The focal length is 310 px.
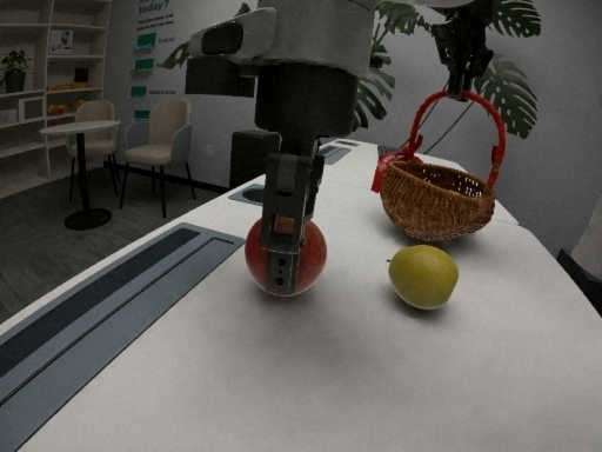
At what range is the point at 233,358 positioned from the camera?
19.7cm

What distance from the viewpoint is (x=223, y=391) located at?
170 millimetres

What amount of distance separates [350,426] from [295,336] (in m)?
0.086

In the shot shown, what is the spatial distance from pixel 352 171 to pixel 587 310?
629 millimetres

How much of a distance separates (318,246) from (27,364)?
244mm

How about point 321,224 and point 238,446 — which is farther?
point 321,224

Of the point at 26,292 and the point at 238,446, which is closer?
the point at 238,446

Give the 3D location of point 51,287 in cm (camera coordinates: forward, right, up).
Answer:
(121.1, -129.0, -31.9)

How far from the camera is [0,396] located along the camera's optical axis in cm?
10.8

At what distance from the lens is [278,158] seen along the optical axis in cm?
17.3

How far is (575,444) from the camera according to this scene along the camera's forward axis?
0.387ft

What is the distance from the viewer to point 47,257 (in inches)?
56.55

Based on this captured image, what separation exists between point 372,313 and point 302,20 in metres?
0.235

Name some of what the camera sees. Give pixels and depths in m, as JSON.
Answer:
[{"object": "brown wicker basket", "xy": [423, 199], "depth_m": 0.360}, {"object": "yellow green pear", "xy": [432, 280], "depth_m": 0.246}]

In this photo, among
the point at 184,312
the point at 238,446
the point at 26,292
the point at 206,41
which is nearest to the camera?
the point at 238,446

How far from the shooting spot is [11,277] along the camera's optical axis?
1.182 meters

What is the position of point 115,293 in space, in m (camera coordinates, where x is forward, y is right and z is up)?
(0.233, -0.162, -0.059)

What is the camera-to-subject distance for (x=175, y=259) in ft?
0.982
